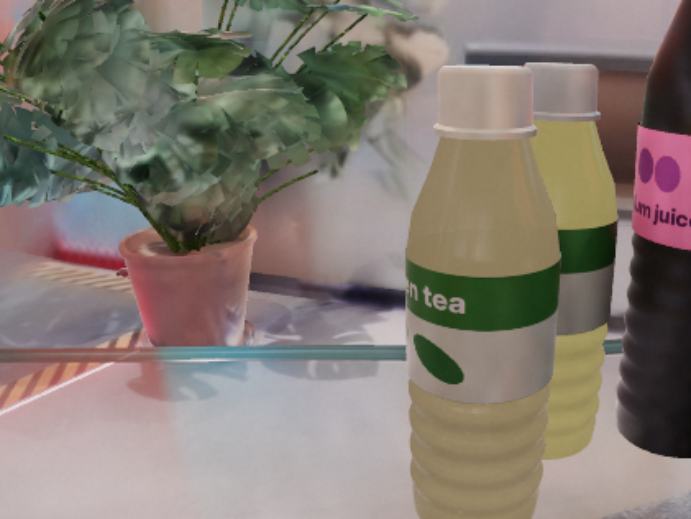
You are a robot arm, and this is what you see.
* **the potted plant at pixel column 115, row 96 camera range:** 31in.
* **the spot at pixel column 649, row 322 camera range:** 10in.
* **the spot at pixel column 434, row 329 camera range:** 8in.
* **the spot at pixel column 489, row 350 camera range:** 8in.
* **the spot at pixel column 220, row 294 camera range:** 47in.
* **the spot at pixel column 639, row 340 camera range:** 10in.
